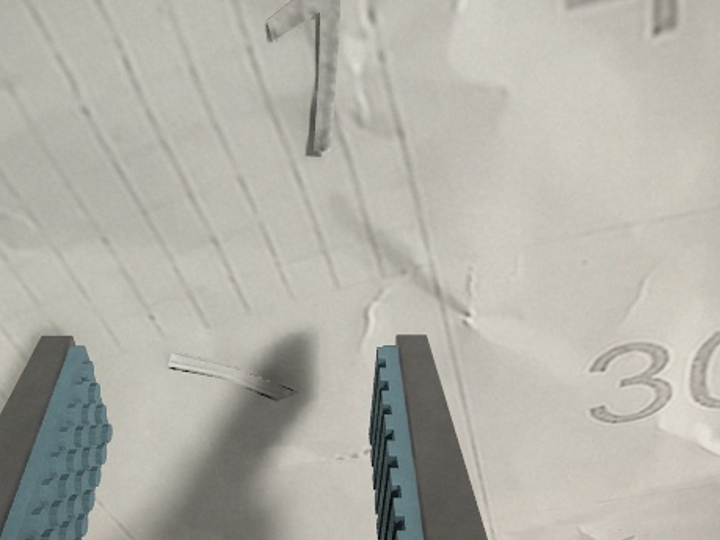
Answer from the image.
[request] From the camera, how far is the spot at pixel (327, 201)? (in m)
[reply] 0.13
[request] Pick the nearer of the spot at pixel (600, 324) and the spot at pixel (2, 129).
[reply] spot at pixel (2, 129)
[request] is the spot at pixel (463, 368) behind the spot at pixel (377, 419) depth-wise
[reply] yes
